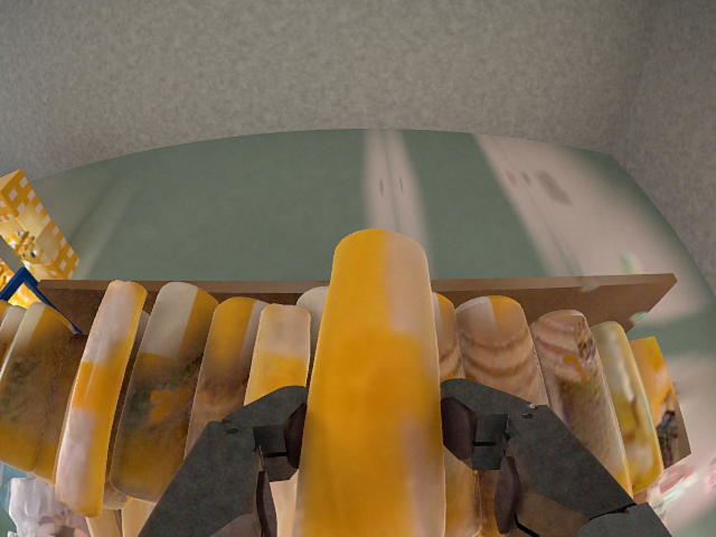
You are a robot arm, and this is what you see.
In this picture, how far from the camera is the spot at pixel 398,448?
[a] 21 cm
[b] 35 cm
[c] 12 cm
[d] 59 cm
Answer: [c]
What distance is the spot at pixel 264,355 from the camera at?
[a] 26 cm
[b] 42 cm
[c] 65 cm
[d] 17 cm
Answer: [a]
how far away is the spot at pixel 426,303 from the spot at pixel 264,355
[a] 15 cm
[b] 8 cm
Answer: [a]
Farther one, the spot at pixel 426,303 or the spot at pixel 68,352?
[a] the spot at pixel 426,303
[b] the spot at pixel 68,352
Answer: [b]
